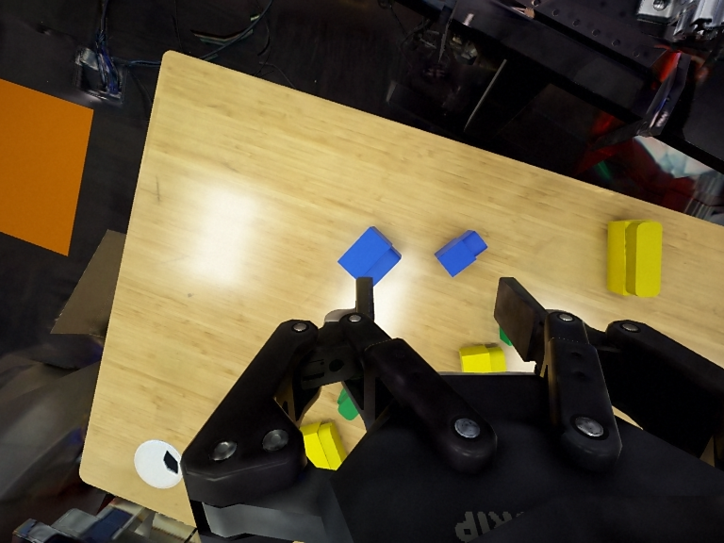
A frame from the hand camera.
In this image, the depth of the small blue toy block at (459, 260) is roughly 17.0 inches.
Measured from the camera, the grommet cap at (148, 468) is 24.3 inches away.
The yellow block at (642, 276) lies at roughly 16.2 inches from the camera.
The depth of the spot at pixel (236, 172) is 20.5 inches.
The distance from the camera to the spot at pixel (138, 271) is 22.3 inches.
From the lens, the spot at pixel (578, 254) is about 18.6 inches away.
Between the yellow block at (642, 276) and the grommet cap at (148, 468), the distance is 32.4 inches.
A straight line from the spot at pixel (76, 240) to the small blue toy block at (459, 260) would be 65.4 inches long.
